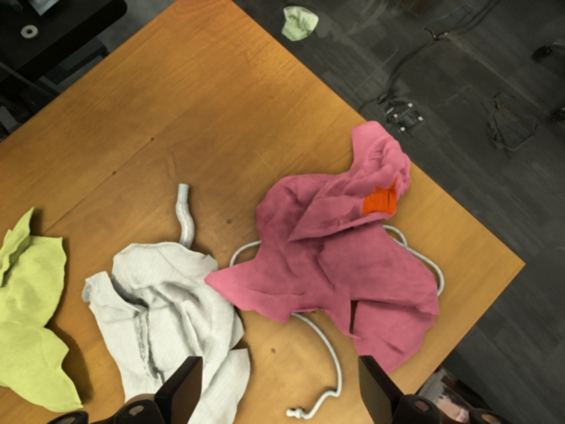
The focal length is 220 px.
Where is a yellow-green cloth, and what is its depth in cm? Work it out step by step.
Pixel: (20, 253)
Edge pixels: (21, 218), (43, 406)
Span in the image = √((43 − 21)² + (406 − 218)²) = 189 px
Real span ≈ 21.1 cm
Depth = focal length × real span / span in the image = 220 × 21.1 / 189 = 24.6 cm
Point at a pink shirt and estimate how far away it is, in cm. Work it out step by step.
Pixel: (321, 247)
Edge pixels: (270, 188), (439, 311)
Span in the image = √((439 − 270)² + (311 − 188)²) = 209 px
Real span ≈ 22.5 cm
Depth = focal length × real span / span in the image = 220 × 22.5 / 209 = 23.7 cm
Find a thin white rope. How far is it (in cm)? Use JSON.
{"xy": [300, 413], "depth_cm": 24.1}
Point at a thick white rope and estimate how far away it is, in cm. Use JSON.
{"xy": [182, 202], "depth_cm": 26.6}
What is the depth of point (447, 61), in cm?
126.6
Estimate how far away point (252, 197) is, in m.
0.280
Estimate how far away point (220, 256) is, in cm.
27.1
